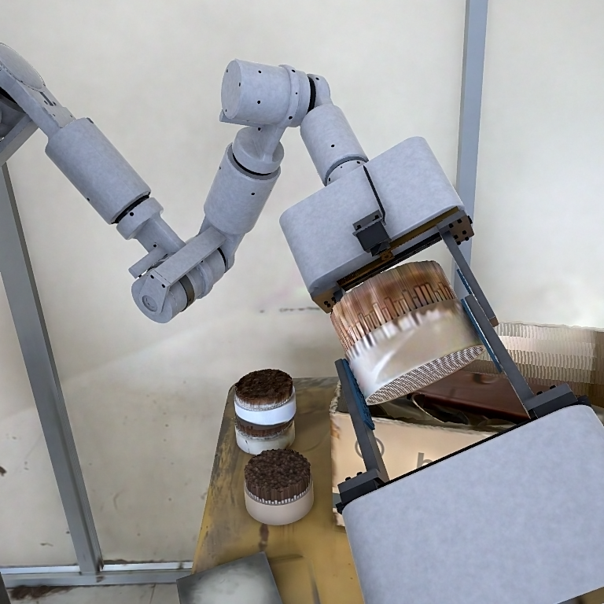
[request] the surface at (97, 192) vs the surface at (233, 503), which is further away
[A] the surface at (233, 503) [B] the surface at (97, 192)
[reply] A
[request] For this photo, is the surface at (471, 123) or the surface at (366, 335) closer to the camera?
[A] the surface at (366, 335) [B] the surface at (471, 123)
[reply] A
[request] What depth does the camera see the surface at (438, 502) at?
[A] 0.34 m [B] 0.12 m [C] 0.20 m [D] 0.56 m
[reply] A
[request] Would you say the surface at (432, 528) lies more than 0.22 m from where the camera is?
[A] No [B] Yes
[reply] B
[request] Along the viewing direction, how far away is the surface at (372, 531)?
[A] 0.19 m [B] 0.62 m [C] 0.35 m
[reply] C
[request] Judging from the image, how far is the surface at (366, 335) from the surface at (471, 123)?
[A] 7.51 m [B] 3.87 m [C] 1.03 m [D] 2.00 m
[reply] C
